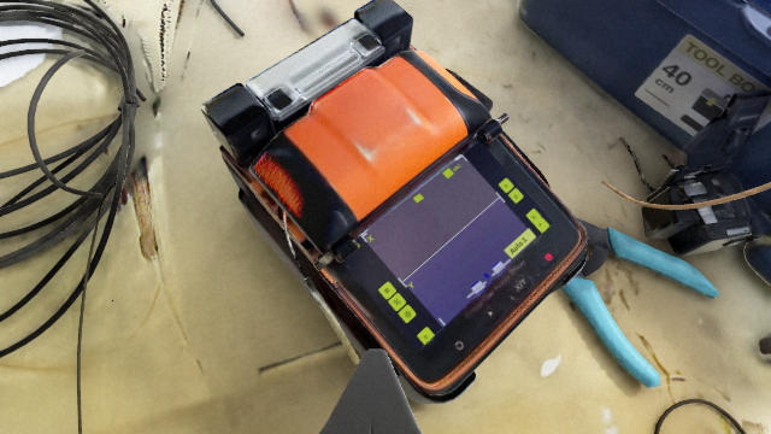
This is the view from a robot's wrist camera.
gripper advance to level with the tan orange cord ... 14 cm
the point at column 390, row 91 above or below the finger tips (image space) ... above
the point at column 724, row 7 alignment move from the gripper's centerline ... 20 cm to the right, then 7 cm up
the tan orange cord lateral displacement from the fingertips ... 19 cm to the right
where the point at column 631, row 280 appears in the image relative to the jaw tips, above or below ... above
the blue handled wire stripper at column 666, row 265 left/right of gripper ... right
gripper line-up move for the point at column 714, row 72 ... 22 cm to the right, then 3 cm up
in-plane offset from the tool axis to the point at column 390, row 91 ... 0 cm to the right, then 4 cm up
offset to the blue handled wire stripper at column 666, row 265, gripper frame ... 20 cm to the right, then 9 cm down, then 19 cm forward
